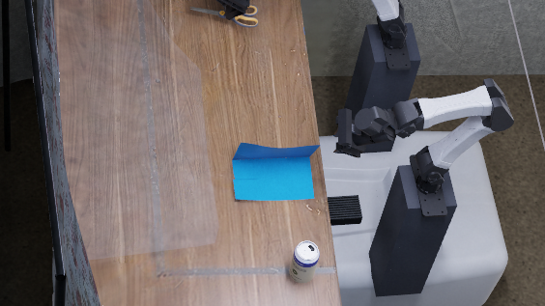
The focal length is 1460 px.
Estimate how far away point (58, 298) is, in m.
2.927
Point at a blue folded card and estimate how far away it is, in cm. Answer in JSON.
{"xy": [272, 182], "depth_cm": 396.9}
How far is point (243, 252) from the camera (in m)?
3.831
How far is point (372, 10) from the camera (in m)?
5.004
